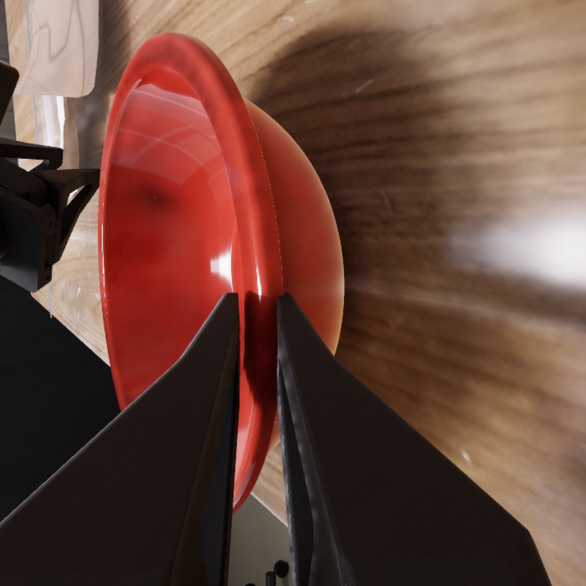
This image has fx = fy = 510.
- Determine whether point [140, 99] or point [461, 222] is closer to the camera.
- point [461, 222]
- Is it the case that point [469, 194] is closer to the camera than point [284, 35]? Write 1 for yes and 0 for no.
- 1
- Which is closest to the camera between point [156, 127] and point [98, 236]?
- point [156, 127]
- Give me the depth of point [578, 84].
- 105 millimeters
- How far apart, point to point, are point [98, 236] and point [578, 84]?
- 199 millimeters
